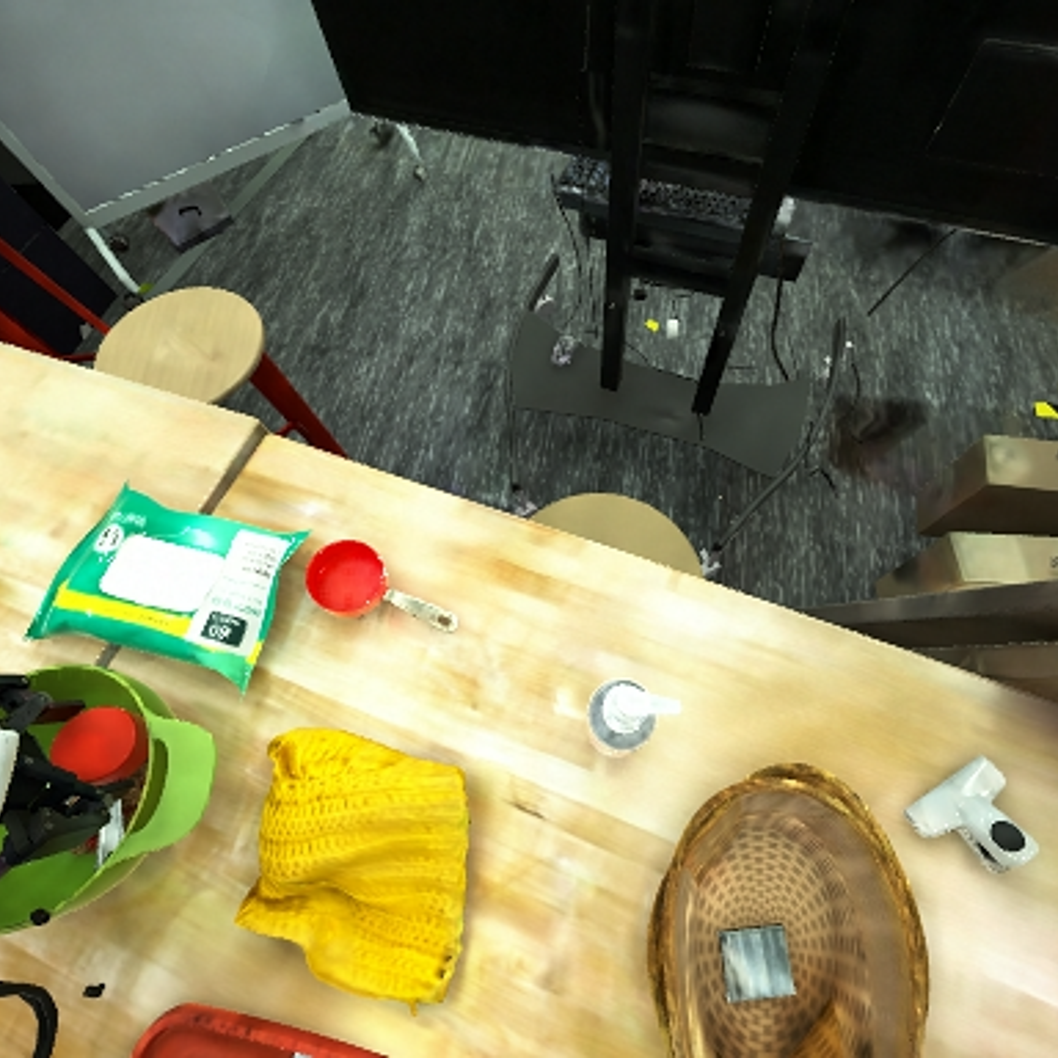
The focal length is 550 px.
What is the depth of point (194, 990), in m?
0.437
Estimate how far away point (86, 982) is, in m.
0.441
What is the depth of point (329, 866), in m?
0.413
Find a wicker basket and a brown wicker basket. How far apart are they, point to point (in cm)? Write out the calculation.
Wicker basket: pixel (781, 772), depth ~ 42.5 cm
Brown wicker basket: pixel (863, 962), depth ~ 39.6 cm
Difference in the image plane ~ 13.3 cm
Depth difference = 42.5 - 39.6 = 2.9 cm
Straight-line distance = sqrt(difference in the image plane**2 + depth difference**2) = sqrt(13.3**2 + 2.9**2) = 13.6 cm
